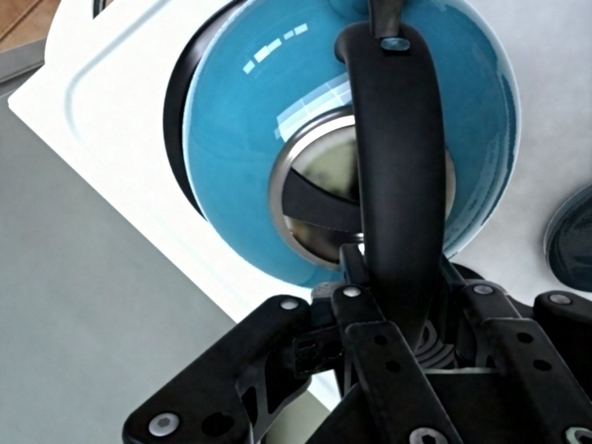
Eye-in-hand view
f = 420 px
The estimated depth of the surface at (126, 31) from the camera is twelve inches.
The distance from the camera to the surface at (354, 95) is five inches.
From the surface at (354, 95) to the surface at (64, 113) it is twelve inches.
From the surface at (483, 194) to the surface at (586, 365) it is five inches.
The surface at (483, 194) has a depth from the camera of nine inches.
The depth of the surface at (64, 113) exceeds that of the surface at (165, 413) by eleven inches.
The direct distance between the surface at (126, 31) and the surface at (259, 398) works out to twelve inches.
The distance from the camera to the surface at (259, 398) is four inches.
